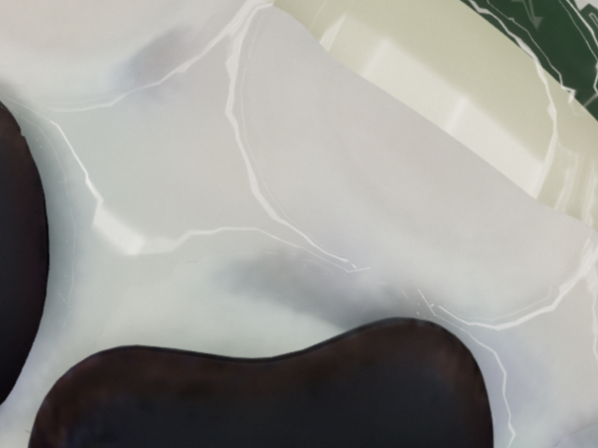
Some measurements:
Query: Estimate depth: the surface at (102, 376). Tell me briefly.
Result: About 5.6 centimetres from the camera.
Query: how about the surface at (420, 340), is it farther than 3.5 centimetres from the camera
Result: yes
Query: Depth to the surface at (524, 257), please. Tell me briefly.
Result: Maybe 10.0 centimetres.
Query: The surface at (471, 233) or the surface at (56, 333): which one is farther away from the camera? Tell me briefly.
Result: The farther one is the surface at (471, 233).
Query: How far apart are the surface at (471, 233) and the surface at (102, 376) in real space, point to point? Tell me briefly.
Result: It comes to 8.3 centimetres.
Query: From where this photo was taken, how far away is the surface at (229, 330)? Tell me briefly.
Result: It's about 8.7 centimetres away.
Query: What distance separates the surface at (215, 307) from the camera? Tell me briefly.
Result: I'd estimate 8.3 centimetres.
